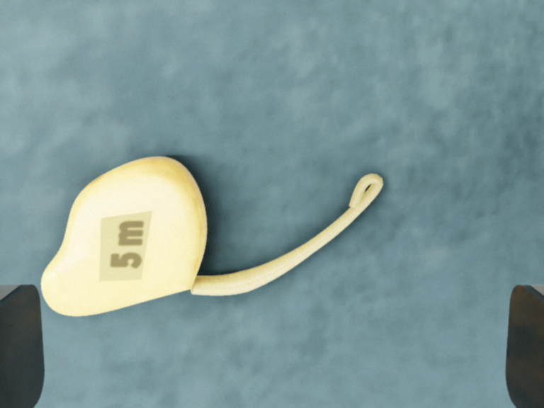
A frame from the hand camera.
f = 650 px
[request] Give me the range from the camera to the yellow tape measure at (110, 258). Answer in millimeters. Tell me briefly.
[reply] I'd estimate 324 mm.
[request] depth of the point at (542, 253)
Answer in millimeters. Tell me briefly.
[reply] It's roughly 361 mm from the lens.
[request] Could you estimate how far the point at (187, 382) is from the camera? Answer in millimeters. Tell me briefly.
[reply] Depth: 372 mm.
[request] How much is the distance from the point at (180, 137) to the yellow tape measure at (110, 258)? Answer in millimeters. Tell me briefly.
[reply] Around 74 mm, point to point.
